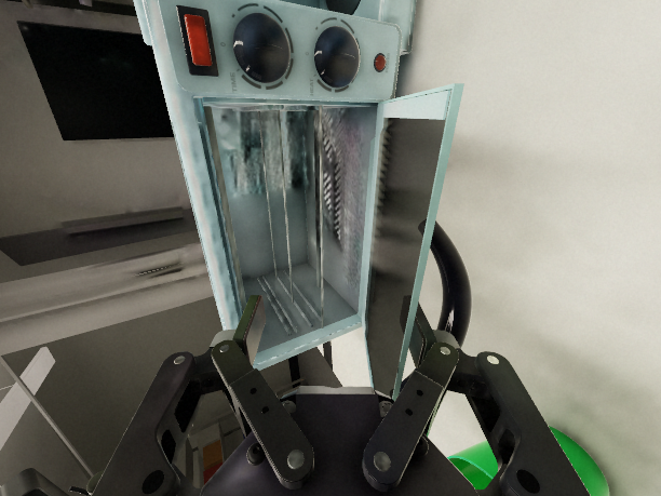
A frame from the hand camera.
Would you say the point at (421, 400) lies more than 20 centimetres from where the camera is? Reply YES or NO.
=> NO
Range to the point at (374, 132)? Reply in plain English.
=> Depth: 24.5 centimetres.
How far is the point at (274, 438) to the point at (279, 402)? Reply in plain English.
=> Just about 1.1 centimetres.
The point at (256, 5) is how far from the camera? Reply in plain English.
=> The depth is 15.5 centimetres.
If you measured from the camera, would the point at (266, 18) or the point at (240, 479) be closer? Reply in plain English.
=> That's the point at (240, 479).
